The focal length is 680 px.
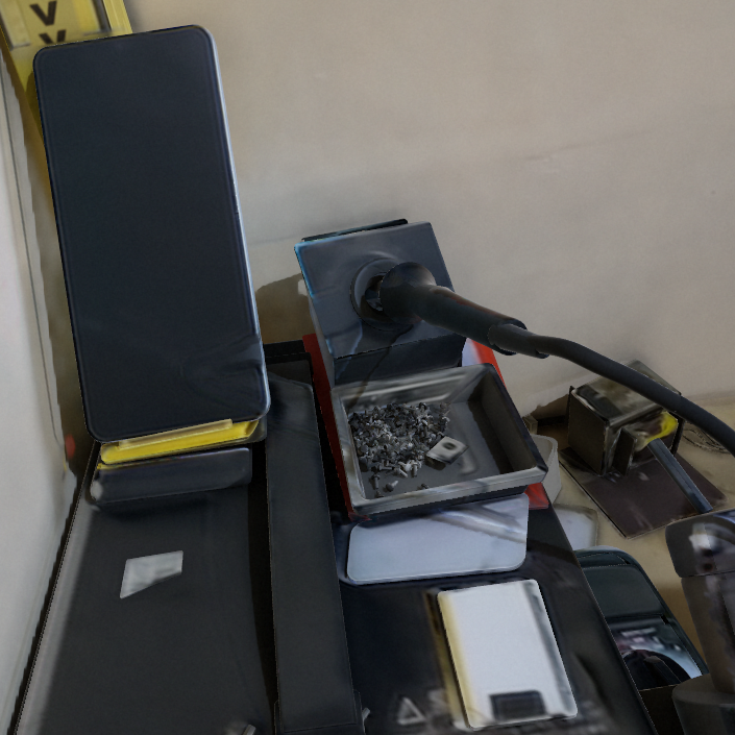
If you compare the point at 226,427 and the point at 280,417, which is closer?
the point at 226,427

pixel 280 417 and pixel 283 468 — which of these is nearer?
pixel 283 468

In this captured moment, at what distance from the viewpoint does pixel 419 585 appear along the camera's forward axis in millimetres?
253

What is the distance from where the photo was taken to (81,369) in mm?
281

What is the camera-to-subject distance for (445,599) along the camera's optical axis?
0.805 ft

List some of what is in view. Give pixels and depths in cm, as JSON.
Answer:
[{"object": "black phone", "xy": [175, 162], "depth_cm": 28.6}, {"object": "pale rounded rectangular slab", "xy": [372, 558], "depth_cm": 26.0}]

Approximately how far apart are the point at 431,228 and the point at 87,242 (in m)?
0.156

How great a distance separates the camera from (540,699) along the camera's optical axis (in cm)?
21.7

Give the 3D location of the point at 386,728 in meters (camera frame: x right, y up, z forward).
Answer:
(0.005, -0.111, 0.213)

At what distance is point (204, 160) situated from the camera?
28.7cm

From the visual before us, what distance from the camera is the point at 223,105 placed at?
0.289 metres

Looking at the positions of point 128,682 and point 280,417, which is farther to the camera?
point 280,417

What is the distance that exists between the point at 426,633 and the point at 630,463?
265mm

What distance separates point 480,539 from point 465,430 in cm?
6.0

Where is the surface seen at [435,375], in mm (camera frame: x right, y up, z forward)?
(31, -4, 320)

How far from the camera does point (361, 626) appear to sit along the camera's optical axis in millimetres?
240

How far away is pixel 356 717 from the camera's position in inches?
8.31

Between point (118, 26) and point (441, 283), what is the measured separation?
7.44 inches
